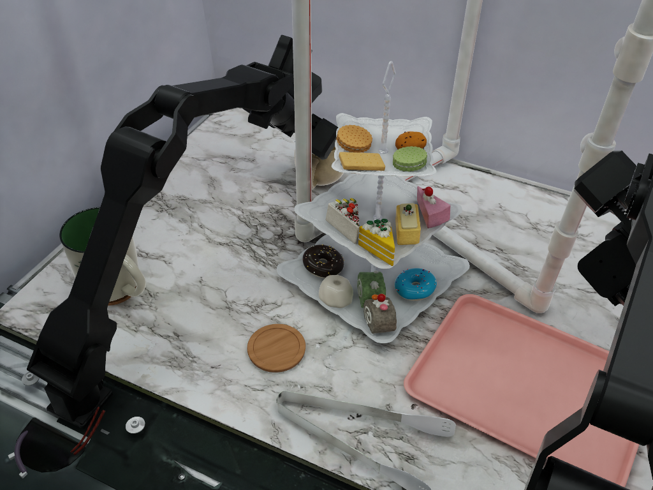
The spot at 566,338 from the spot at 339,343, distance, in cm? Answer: ~34 cm
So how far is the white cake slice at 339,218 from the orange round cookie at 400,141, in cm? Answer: ~14 cm
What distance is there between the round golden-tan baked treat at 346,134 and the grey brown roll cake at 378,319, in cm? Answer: ~27 cm
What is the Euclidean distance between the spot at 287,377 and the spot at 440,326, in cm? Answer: ~25 cm
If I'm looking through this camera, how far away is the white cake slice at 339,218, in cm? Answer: ~101 cm
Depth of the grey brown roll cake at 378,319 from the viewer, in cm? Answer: ~101 cm
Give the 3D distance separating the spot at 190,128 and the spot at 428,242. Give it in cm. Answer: ~60 cm
